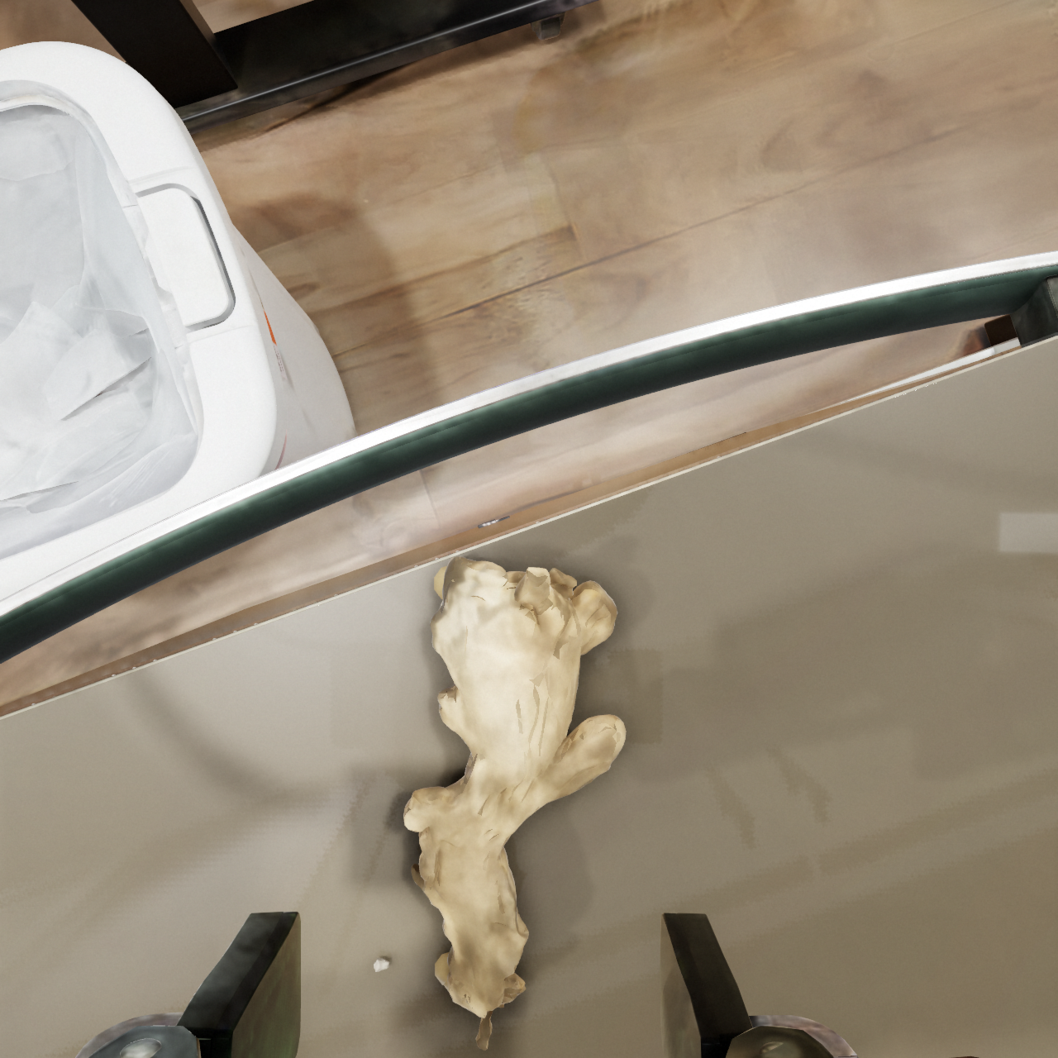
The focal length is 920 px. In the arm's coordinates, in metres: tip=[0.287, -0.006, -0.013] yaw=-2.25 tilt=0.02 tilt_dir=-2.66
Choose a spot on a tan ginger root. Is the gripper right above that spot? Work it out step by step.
Tan ginger root: pixel (507, 629)
Where the gripper would land: (490, 847)
Gap right in the picture ≈ 0.004 m
Gap up in the picture ≈ 0.048 m
Picture right, in the arm's axes = (cos(yaw), sin(yaw)) = (cos(-2.25), sin(-2.25)) = (-0.628, -0.778)
Picture up, in the arm's axes = (-sin(yaw), cos(yaw)) = (0.778, -0.628)
Move = gap right × picture right + gap up × picture up = 0.004 × (-0.628, -0.778) + 0.048 × (0.778, -0.628) = (0.035, -0.033) m
Goal = tip + move = (0.287, -0.006) + (0.035, -0.033) = (0.322, -0.039) m
Length of the move = √(0.035² + (-0.033)²) = 0.048 m
Lined up (within 0.02 m)? 0.048 ≥ 0.02, so no
